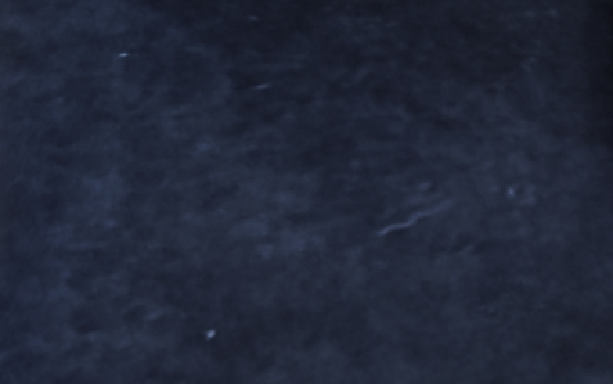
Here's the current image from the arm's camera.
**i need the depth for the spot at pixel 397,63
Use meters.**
around 0.234 meters

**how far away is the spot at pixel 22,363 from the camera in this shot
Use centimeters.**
around 23.7 centimeters

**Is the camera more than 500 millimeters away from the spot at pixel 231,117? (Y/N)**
N

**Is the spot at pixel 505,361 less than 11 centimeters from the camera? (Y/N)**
N

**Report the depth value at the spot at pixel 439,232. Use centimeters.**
around 21.9 centimeters

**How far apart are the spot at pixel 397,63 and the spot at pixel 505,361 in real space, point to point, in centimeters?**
around 6.9 centimeters

